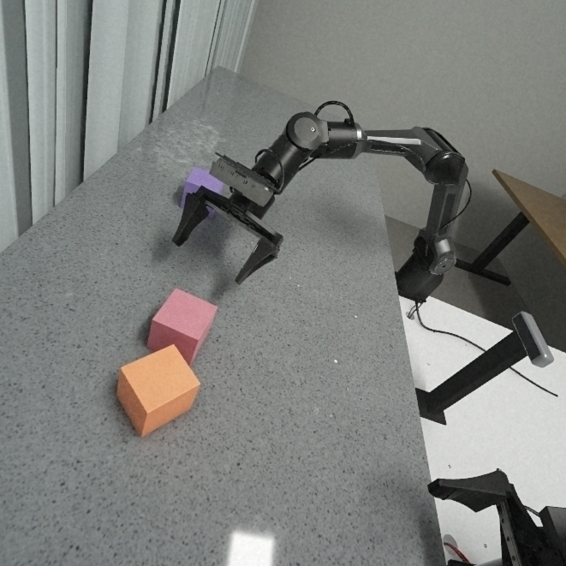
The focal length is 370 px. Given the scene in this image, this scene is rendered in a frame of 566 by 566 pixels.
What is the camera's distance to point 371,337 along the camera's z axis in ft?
2.11

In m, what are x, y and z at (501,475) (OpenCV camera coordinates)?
(0.220, 0.193, 0.374)

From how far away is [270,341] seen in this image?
562 mm

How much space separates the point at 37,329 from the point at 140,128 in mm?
588

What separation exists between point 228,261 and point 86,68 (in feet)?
1.30

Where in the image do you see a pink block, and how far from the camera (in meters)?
(187,318), 0.462 meters

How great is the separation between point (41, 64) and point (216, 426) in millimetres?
496

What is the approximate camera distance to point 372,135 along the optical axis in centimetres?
58.1

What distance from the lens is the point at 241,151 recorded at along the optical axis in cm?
95.5

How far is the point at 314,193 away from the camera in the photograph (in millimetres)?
934

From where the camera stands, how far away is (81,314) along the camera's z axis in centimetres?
48.5

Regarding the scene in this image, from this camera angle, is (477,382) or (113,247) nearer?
(113,247)

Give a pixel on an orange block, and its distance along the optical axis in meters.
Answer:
[161,393], 0.389 meters

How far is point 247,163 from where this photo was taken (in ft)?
3.01

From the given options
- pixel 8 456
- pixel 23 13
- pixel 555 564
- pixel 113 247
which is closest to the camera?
pixel 555 564

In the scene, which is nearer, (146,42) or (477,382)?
(477,382)

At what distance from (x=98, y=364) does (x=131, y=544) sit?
191mm

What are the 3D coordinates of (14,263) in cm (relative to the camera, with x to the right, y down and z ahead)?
(-35.8, -2.7, 50.1)

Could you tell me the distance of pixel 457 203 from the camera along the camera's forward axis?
2.397 feet
